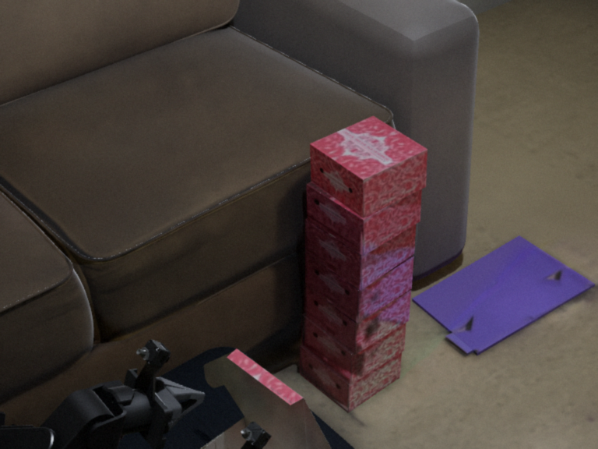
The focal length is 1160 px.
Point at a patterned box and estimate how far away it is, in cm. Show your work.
Position in the image: (391, 173)
Opposite edges: (321, 188), (415, 141)
Size in the image = sqrt((415 - 321)^2 + (188 - 141)^2) = 105 px
True size: about 17.8 cm
Depth = focal length * true size / size in the image = 1160 * 17.8 / 105 = 196.6 cm
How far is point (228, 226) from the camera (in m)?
1.981
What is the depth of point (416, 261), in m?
2.425
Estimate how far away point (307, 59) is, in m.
2.397
